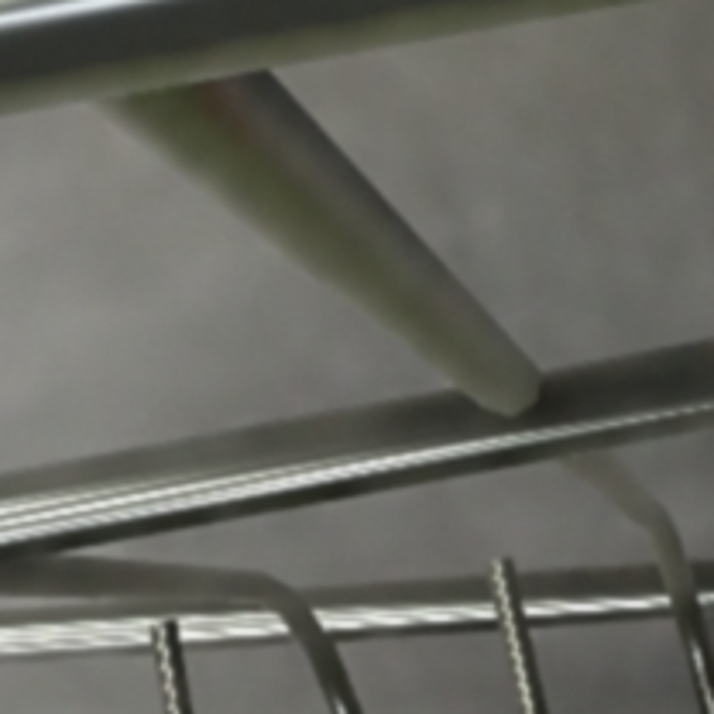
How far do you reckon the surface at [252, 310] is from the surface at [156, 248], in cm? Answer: approx. 4.9 centimetres
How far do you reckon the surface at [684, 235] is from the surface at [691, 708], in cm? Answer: approx. 17.9 centimetres
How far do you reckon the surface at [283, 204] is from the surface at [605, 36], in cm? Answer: approx. 60.0 centimetres
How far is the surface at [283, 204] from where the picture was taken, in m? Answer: approx. 0.034 metres
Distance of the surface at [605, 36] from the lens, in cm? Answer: approx. 61.1 centimetres
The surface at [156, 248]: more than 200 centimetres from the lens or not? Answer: no
